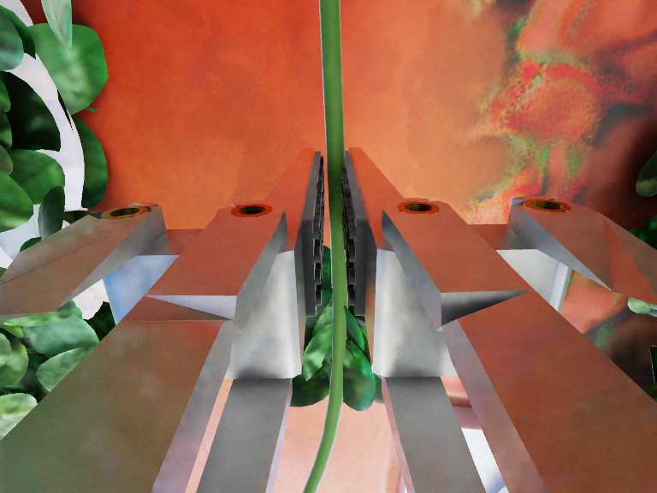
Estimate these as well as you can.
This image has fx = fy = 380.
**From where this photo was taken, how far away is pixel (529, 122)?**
7.6 in.

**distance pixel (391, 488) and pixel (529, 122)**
11.8 in.

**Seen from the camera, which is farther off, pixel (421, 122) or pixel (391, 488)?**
Pixel (391, 488).

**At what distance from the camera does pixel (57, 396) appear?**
0.9 in.

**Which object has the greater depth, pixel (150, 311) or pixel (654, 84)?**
Pixel (654, 84).

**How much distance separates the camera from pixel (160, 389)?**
0.9 in.

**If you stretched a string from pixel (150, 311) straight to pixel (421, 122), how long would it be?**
7.5 in.

